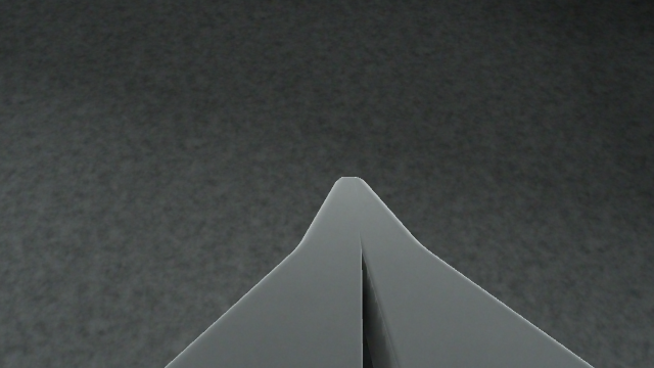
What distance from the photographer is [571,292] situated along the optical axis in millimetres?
541

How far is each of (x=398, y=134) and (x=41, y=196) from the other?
0.379 metres

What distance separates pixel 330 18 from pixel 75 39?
31.7 cm

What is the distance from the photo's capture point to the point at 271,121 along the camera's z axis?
64.5cm

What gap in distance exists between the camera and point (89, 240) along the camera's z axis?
560mm

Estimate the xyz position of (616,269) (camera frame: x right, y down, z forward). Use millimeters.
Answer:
(279, 82, 555)

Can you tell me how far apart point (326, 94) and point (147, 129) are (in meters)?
0.205

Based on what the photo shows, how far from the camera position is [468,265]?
1.817 ft

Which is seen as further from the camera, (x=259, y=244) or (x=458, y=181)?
(x=458, y=181)

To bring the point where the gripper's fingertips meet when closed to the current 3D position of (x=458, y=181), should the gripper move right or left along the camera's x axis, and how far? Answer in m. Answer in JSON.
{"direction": "right", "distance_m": 0.134}

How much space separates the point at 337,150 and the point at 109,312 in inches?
10.94

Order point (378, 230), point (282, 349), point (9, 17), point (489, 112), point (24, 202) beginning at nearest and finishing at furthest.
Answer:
point (282, 349), point (378, 230), point (24, 202), point (489, 112), point (9, 17)

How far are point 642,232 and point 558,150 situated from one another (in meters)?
0.118

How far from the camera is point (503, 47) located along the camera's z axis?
28.16 inches

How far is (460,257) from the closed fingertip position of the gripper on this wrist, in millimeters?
475

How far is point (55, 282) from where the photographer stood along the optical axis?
0.536 m

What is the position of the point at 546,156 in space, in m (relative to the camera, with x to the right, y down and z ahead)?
(0.238, -0.029, 0.626)

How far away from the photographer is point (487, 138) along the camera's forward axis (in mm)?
638

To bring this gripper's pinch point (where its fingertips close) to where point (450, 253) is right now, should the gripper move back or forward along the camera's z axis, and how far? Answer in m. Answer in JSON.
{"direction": "forward", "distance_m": 0.455}

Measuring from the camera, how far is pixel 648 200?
1.961 feet

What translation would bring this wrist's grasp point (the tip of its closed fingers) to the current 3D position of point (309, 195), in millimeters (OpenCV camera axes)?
(-22, 8, 487)

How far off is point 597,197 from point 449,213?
158 mm

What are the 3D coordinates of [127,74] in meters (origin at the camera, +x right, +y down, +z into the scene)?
(-0.235, -0.129, 0.678)

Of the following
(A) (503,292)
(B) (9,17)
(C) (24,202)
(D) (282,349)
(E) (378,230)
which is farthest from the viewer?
(B) (9,17)

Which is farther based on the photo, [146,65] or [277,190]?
[146,65]

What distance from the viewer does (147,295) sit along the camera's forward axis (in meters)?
0.530

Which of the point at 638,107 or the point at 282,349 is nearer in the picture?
the point at 282,349
